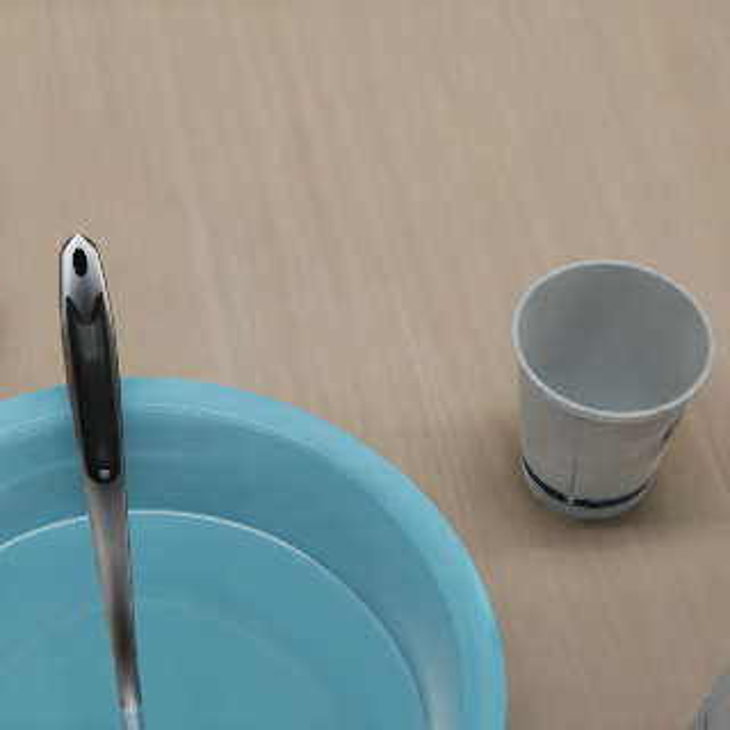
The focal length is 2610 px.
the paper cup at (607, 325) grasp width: 7 centimetres
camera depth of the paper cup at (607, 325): 107 centimetres
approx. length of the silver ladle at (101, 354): 18 centimetres
